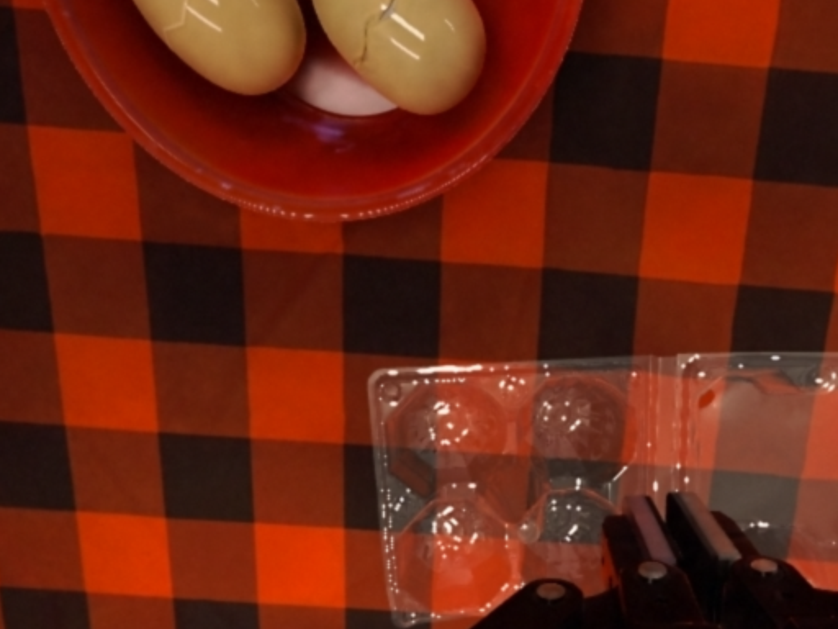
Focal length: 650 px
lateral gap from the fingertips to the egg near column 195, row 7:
13.3 centimetres left
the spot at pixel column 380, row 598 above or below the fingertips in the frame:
below
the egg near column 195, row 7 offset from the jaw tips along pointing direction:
7.0 centimetres
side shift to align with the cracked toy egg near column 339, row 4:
9.0 centimetres left
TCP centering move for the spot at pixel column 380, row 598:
9.8 centimetres left, 9.1 centimetres down
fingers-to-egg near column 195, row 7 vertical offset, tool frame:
14.1 centimetres up
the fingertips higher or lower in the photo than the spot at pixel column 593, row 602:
higher
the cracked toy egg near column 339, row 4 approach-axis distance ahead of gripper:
7.5 centimetres
